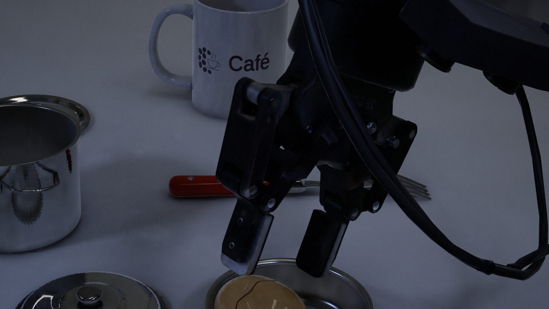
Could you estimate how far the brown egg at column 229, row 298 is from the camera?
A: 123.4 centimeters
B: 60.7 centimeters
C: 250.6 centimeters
B
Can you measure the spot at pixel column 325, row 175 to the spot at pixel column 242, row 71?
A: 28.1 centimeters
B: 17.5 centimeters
A
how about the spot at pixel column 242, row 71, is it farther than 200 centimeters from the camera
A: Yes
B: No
B
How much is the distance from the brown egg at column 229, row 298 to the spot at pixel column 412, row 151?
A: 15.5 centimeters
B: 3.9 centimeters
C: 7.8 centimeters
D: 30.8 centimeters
D
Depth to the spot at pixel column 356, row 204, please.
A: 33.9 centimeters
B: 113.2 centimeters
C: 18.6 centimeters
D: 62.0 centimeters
D
